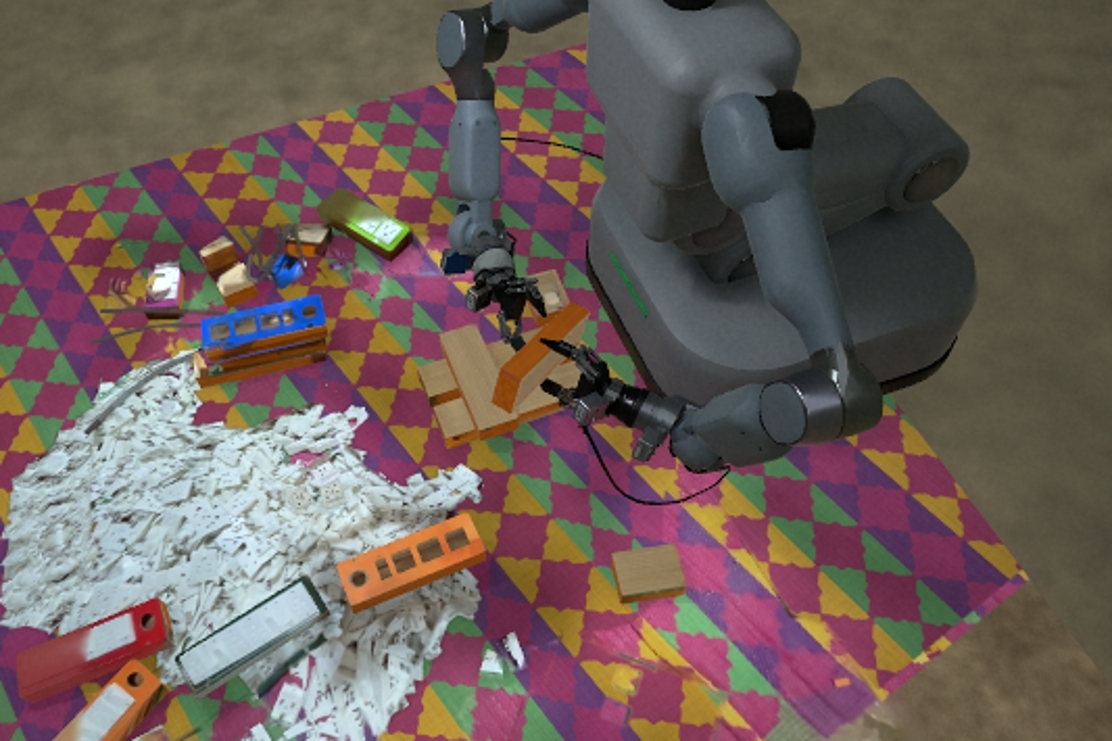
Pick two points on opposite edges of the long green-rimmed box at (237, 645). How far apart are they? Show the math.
Physical size ≈ 24.4 cm
Edges: (183, 680), (318, 594)
Size in pixels = √((318 − 183)² + (680 − 594)²) = 160 px
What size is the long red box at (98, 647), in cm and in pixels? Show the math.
Physical size ≈ 25.8 cm
Edges: (16, 681), (170, 619)
Size in pixels = √((170 − 16)² + (681 − 619)²) = 166 px
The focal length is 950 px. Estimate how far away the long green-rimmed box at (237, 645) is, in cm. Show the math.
Depth = focal length × physical size ÷ size in pixels = 950 × 24.4 ÷ 160 = 144.9 cm
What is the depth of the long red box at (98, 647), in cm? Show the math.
Depth = focal length × physical size ÷ size in pixels = 950 × 25.8 ÷ 166 = 147.7 cm
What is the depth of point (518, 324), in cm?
170.0
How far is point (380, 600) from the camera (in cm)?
158.1
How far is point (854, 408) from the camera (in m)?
1.116
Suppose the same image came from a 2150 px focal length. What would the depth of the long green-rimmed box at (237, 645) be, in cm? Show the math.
Depth = focal length × physical size ÷ size in pixels = 2150 × 24.4 ÷ 160 = 327.9 cm
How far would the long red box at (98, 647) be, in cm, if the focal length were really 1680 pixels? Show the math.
Depth = focal length × physical size ÷ size in pixels = 1680 × 25.8 ÷ 166 = 261.1 cm
